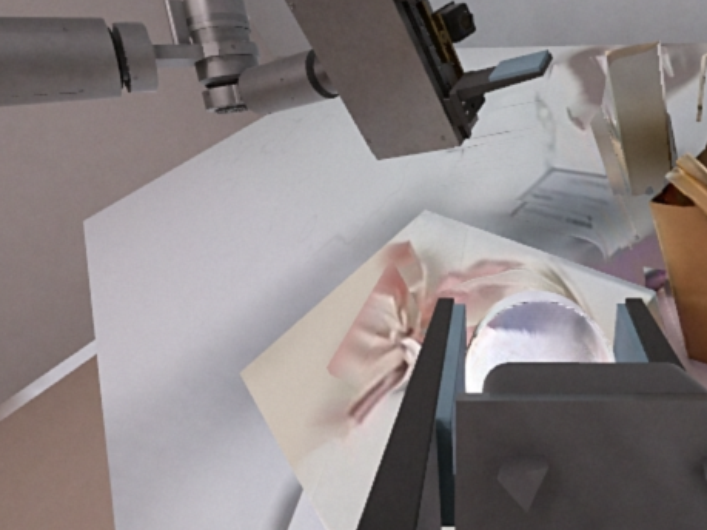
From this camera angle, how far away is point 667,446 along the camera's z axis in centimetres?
3.7

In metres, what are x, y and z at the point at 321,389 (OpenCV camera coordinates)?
(-0.009, 0.082, 0.397)

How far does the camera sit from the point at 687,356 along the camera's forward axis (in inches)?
12.91

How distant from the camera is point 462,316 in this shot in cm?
12.3

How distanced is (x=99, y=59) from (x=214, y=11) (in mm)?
95

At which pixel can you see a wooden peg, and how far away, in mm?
(700, 187), 218 mm

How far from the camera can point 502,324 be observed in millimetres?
136

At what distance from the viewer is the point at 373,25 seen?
32.9 centimetres

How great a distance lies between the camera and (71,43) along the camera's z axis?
1.354 ft

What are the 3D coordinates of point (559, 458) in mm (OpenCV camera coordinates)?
(17, 15, 40)

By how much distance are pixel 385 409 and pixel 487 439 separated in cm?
31.4

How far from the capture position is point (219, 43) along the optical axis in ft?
1.481

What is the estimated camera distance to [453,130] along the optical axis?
0.357m
